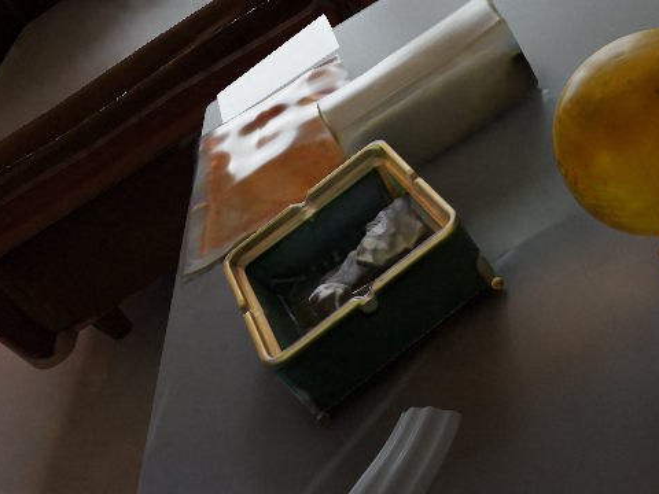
- Please tell me whether the whitish cylinder @ x=412, y=120 or the white rectangular sheet @ x=315, y=40 is farther from the camera.
= white rectangular sheet
- Let me know the depth of the green rectangular container @ x=273, y=312. (in cm) Just the number.
= 47.7
- Can you see whether the point at x=102, y=378 or the long crumpled white tissue @ x=400, y=229 is farther from the camera?
= point at x=102, y=378
- Looking at this photo, is the point at x=24, y=246 farther from the camera than the point at x=467, y=103?
= yes
